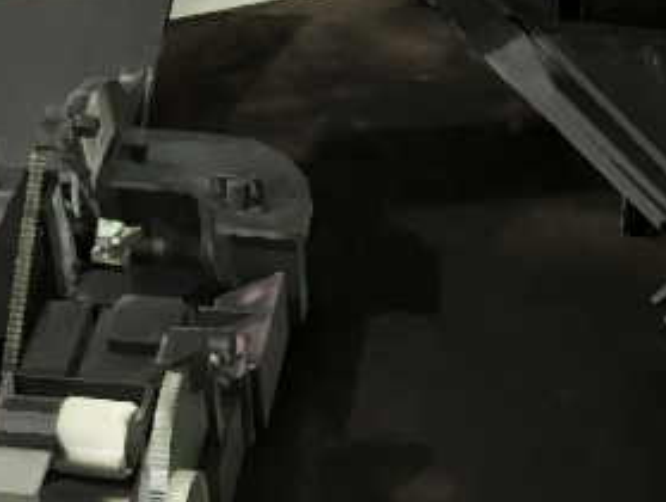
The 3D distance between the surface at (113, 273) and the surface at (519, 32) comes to 15 cm.
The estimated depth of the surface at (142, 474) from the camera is 48 cm.
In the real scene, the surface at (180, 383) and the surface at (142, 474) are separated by 3 cm, point to point.
